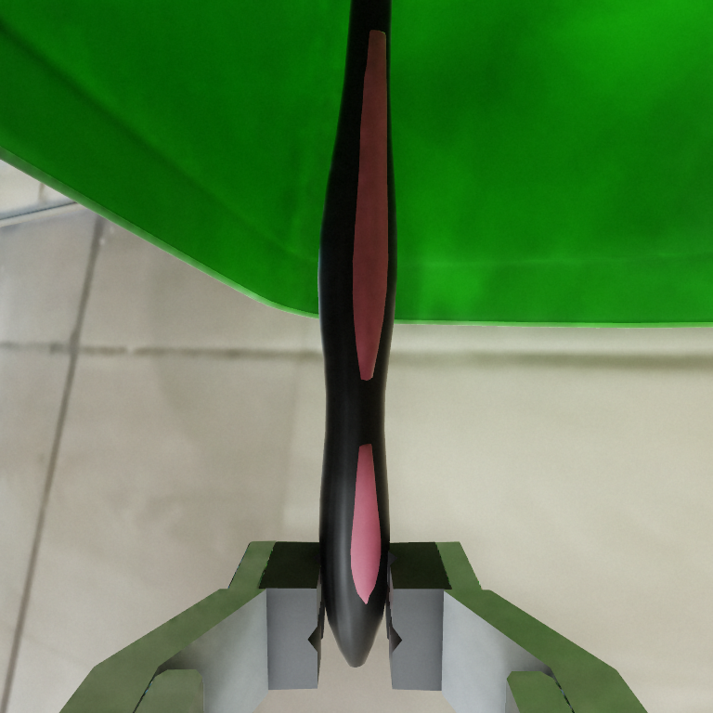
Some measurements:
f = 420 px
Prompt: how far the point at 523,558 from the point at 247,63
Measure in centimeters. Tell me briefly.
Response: Taking depth into account, the point at 523,558 and the point at 247,63 are 14.0 centimeters apart.

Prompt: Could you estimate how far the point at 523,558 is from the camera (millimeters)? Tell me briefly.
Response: In camera coordinates, the point at 523,558 has a depth of 115 millimeters.

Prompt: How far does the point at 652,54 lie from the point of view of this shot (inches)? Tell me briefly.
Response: The point at 652,54 lies at roughly 3.7 inches from the camera.

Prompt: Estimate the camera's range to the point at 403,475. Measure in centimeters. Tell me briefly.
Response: Looking through the camera, the point at 403,475 is about 13.3 centimeters away.

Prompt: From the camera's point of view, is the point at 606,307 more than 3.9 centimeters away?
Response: Yes

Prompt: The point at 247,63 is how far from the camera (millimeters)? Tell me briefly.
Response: The distance from the camera to the point at 247,63 is 91 millimeters.

